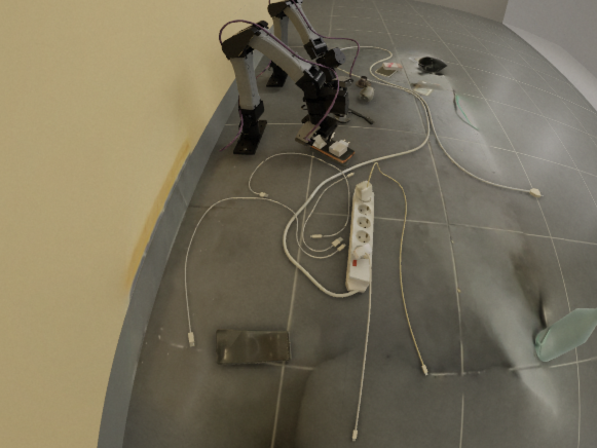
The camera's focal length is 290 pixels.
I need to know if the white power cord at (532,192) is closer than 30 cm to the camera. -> No.
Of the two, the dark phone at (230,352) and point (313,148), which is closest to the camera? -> The dark phone at (230,352).
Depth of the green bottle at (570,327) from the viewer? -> 44.5 cm.
